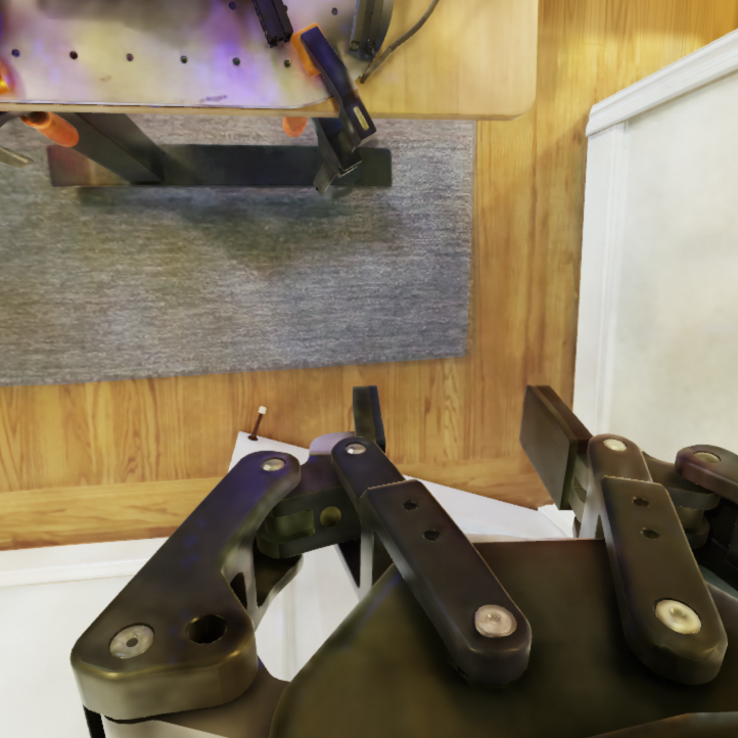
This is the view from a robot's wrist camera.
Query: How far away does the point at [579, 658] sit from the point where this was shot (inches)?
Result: 2.9 inches
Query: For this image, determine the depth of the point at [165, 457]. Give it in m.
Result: 1.243 metres
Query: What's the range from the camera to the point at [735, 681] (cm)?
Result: 7.0 centimetres
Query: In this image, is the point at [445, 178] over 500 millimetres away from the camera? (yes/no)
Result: yes
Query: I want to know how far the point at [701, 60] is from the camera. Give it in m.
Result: 0.919 metres
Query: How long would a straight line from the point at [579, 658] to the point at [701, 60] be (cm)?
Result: 116.0 centimetres
